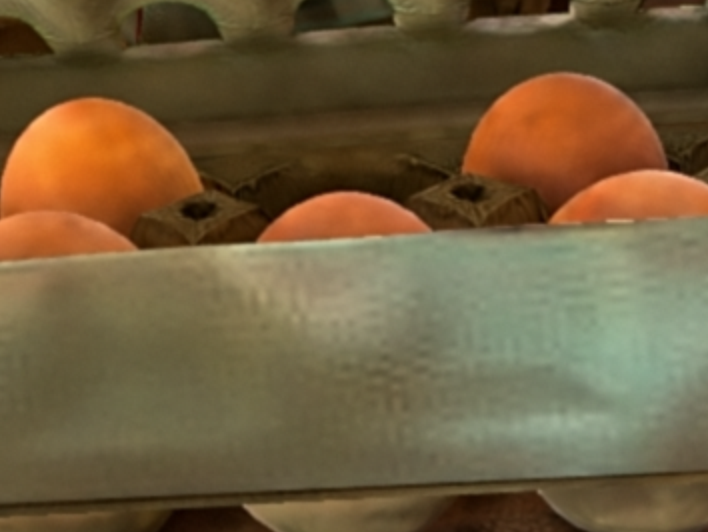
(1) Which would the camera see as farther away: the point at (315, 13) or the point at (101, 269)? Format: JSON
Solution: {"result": "point at (315, 13)"}
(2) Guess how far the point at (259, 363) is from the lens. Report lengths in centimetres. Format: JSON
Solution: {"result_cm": 12.2}
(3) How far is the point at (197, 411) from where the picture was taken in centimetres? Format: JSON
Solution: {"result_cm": 12.4}
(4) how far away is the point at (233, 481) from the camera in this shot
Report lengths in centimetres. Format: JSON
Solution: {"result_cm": 12.5}
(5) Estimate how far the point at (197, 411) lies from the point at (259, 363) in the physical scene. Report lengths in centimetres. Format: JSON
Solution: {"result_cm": 1.1}
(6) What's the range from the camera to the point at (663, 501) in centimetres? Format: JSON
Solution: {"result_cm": 13.8}
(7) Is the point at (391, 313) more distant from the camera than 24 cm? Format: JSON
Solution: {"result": false}
